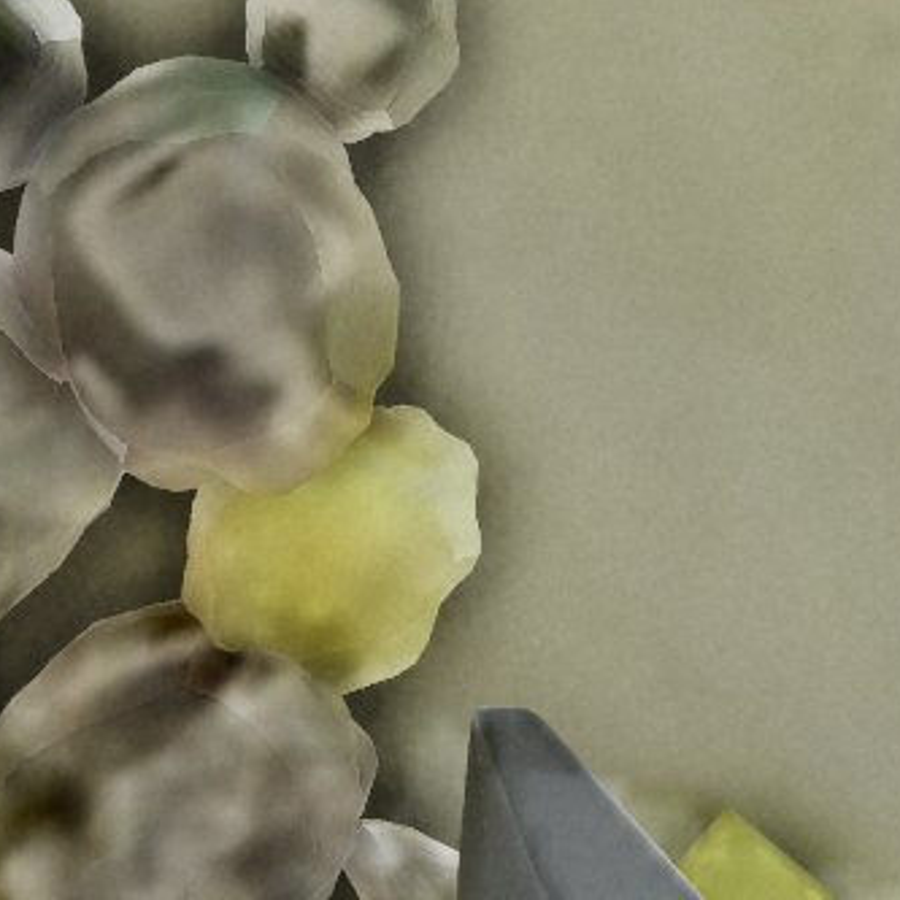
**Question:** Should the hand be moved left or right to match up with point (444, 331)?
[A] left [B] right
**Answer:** B

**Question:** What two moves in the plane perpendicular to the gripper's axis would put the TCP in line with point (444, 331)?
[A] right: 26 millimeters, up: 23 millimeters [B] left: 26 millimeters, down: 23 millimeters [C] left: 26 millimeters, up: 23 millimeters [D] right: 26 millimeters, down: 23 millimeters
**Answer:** D

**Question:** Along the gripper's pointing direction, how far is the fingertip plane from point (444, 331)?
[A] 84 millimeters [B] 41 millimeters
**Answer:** A

